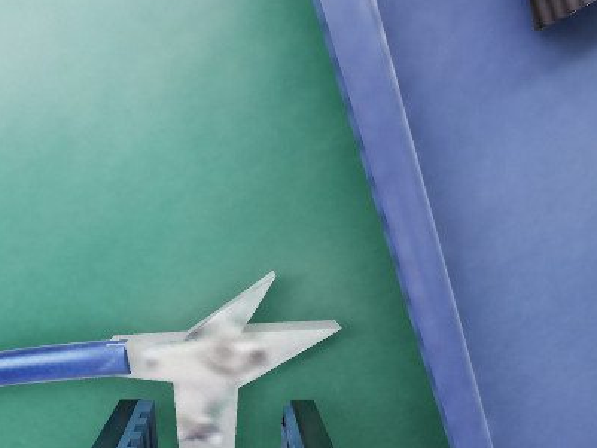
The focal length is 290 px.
Find the distance between point (588, 264) and the camera. (in inches) No need to be exact. Just the number.
4
Say the depth of point (572, 427). (in inches) No need to be exact. Just the number.
4
Work out how far point (399, 78) is from the camera's viewpoint. (in inches) No need to be exact. Just the number.
3
Compute the depth of point (560, 371) in camera coordinates. (in inches) No need to be exact. Just the number.
4
